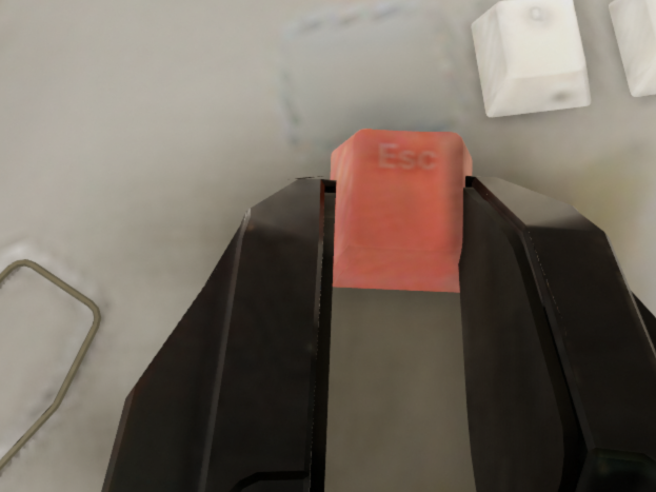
What's the camera's distance to the point at (298, 322)?

68 millimeters.

Estimate the depth separation of the point at (379, 262) relative to the point at (593, 297).

35 millimeters.

How much farther away does the point at (315, 187) sit than the point at (152, 479)?

36 millimeters.

Roughly how far is the point at (223, 284) from the point at (298, 322) in the actual scene?

15 millimeters.

